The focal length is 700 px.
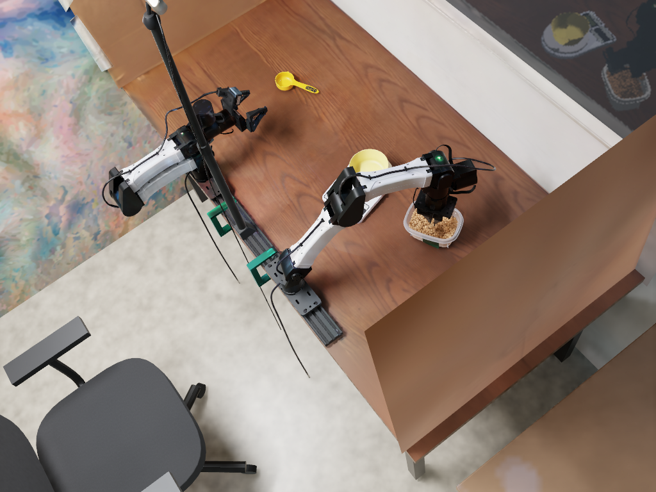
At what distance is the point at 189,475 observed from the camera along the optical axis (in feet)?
6.832

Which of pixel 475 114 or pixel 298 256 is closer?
pixel 298 256

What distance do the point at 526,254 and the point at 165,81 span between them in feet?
5.316

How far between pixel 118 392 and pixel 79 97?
102.7 centimetres

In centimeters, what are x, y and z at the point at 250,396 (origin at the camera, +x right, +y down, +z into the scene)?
(-29.5, 57.7, 267.2)

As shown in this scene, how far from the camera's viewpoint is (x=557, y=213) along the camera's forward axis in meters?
1.281

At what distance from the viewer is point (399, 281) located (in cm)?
200.2

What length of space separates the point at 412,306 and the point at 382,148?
113.2 centimetres

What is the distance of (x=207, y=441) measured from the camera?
2.613 meters

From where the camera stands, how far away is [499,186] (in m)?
2.104

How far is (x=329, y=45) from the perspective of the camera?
2.465m

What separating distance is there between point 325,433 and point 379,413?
2.591ft

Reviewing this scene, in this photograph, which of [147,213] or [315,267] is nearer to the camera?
[315,267]

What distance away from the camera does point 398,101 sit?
2308mm

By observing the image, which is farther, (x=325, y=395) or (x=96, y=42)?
(x=325, y=395)

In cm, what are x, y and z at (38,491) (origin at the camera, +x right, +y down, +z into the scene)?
(-81.0, 68.8, 195.7)

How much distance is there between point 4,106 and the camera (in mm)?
2287
